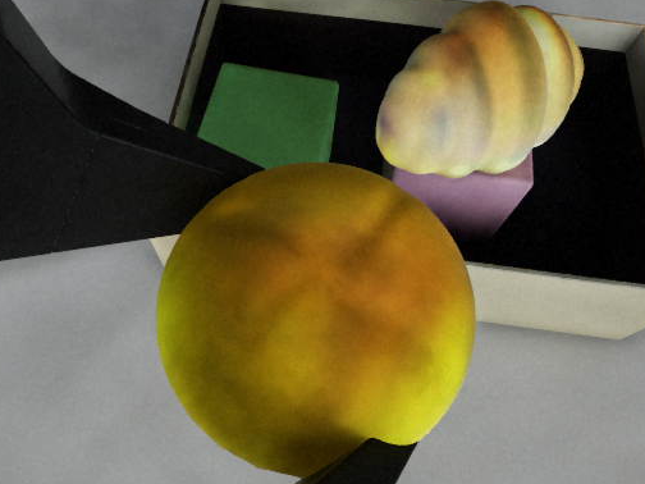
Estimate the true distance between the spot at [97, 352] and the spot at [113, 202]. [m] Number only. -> 0.172
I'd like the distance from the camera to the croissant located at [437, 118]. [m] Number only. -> 0.206
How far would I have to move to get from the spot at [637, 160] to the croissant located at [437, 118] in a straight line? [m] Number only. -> 0.135
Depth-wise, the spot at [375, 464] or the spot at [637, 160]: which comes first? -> spot at [375, 464]
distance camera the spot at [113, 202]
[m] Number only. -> 0.107
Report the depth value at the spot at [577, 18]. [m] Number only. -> 0.282
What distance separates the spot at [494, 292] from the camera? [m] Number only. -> 0.235
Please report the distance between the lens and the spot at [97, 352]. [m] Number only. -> 0.253
